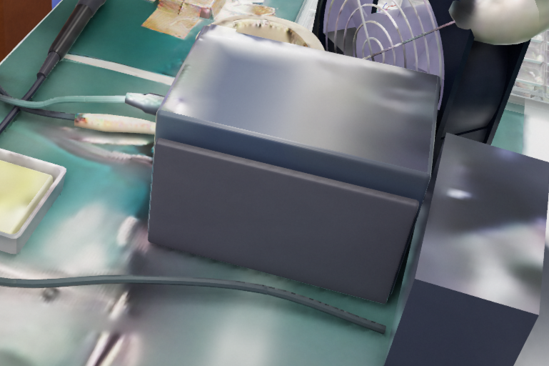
1. How wide is the dark grey soldering station at (243,154) in cm?
Around 15 cm across.
2. Which is the more distant of the dark grey box at (495,279) and the grey-green cable at (94,98)?
The grey-green cable is more distant.
3. I'd like the distance from the camera to the dark grey soldering station at (243,154). Give it in cm.
Close to 50 cm.
4. Measure how far the dark grey soldering station at (243,154) and the grey-green cable at (94,98) are from each other. Give it in cm.
My estimate is 16 cm.
